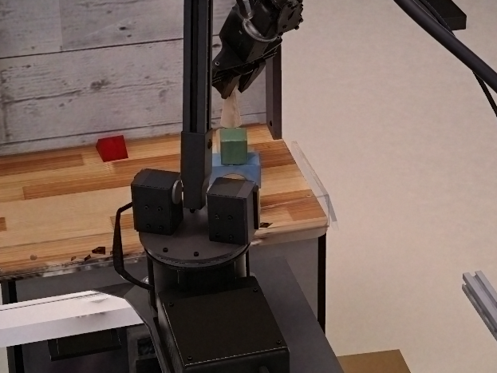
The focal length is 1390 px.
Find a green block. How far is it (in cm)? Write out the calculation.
Pixel: (230, 136)
Endpoints: (233, 128), (234, 164)
Size in pixels = √((234 - 233)² + (164 - 128)²) = 36 px
Physical size ≈ 3.8 cm
Distance = focal length × physical size / size in pixels = 1390 × 3.8 / 36 = 146.7 cm
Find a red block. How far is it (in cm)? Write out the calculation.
Pixel: (116, 143)
Endpoints: (98, 151), (125, 146)
Size in pixels = √((125 - 98)² + (151 - 146)²) = 27 px
Physical size ≈ 3.2 cm
Distance = focal length × physical size / size in pixels = 1390 × 3.2 / 27 = 164.7 cm
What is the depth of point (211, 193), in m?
1.193
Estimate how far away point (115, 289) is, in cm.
132.2
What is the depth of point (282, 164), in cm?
158.3
